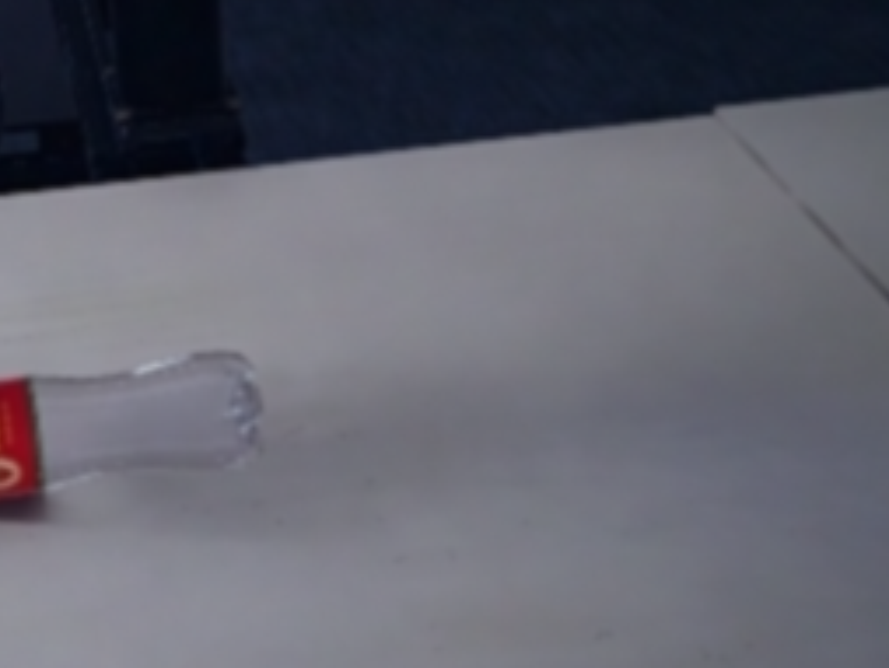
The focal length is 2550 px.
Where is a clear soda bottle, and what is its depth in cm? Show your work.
Location: (36, 414)
Endpoints: (35, 378), (49, 489)
Size in pixels = √((49 - 35)² + (489 - 378)²) = 112 px
True size ≈ 5.5 cm
Depth = focal length × true size / size in pixels = 2550 × 5.5 / 112 = 125.2 cm
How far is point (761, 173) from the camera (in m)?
1.566
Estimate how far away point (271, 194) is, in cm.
159.4
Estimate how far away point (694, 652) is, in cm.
111.0
